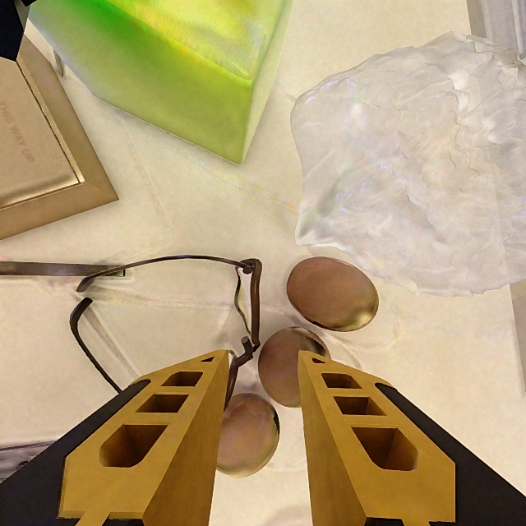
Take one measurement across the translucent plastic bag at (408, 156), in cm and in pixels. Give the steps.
True span ≈ 18.4 cm
Endpoints: (408, 47), (408, 290)
Apparent span = 290 - 47 = 243 px
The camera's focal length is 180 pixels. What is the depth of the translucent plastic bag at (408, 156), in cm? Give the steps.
Depth = focal length * true span / apparent span = 180 * 18.4 / 243 = 13.6 cm
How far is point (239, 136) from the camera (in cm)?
12.0
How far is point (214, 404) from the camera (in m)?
0.062
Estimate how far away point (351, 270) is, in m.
0.142
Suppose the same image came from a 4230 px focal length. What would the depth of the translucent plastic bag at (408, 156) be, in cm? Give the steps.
Depth = focal length * true span / apparent span = 4230 * 18.4 / 243 = 320.3 cm
